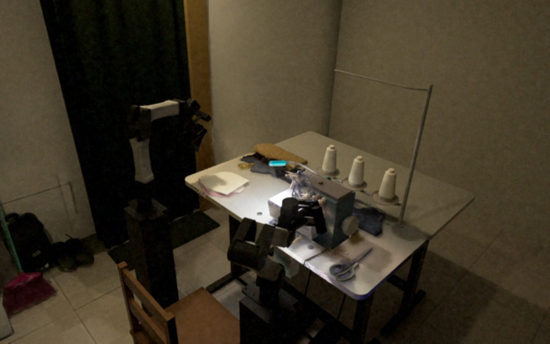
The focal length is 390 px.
Please give distance of the white fabric at pixel x=224, y=178 from the pink broom at pixel x=23, y=298.

Close to 1.31 meters.

which of point x=132, y=190 and the pink broom at pixel x=23, y=298 does the camera see from farther away

Point x=132, y=190.

Work out how far the white fabric at pixel x=224, y=178 is from the camera's viewpoint.

Estimated at 1.96 meters.

